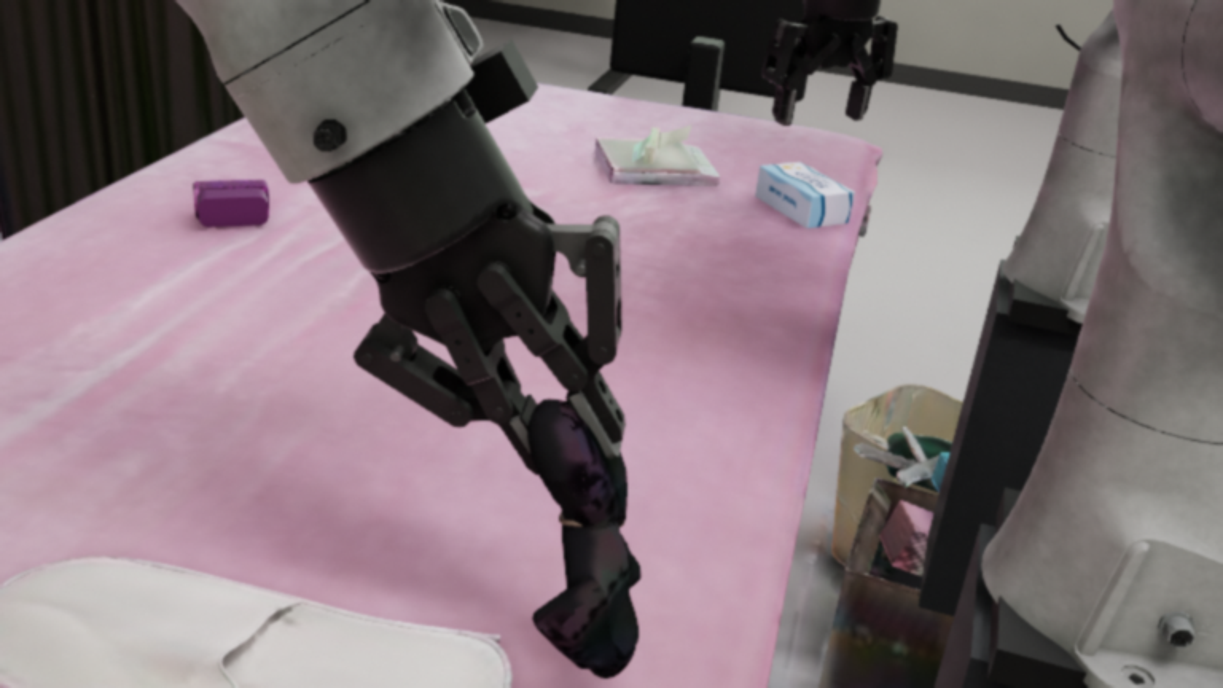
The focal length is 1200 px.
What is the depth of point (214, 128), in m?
1.934
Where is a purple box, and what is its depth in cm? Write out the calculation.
Position in the image: (239, 196)
Edges: (194, 203), (269, 203)
Size in the image = 269 - 194 = 75 px
Actual size: about 6.5 cm
Distance = focal length * actual size / size in the image = 1200 * 6.5 / 75 = 104.0 cm
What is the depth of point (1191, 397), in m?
0.591
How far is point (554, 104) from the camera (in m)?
1.559
